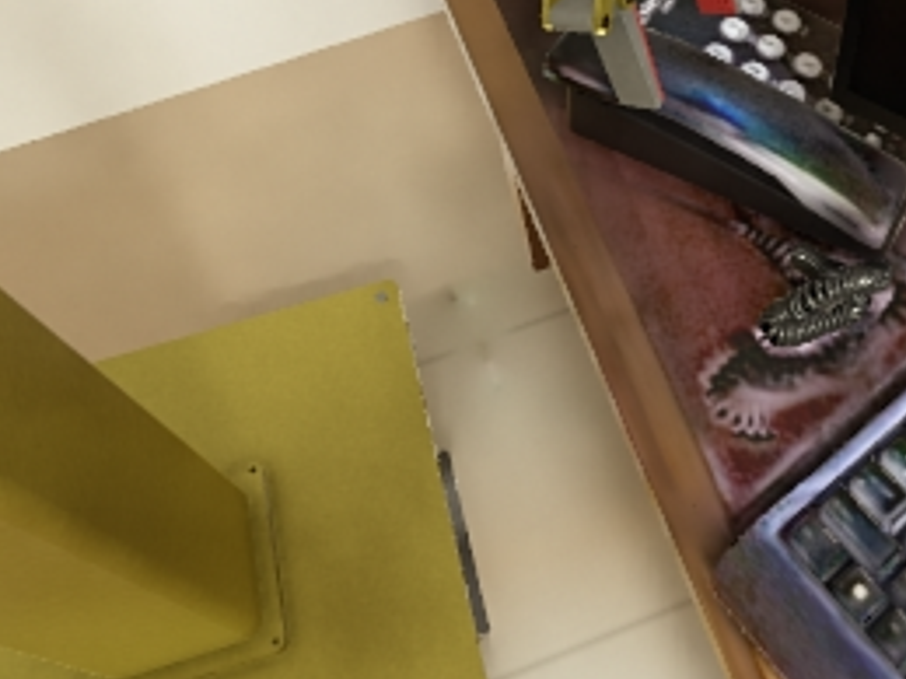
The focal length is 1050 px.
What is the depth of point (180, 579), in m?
0.769
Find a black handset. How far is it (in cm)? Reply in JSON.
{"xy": [704, 103], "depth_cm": 54.3}
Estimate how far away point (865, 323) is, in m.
0.552
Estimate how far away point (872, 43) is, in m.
0.473
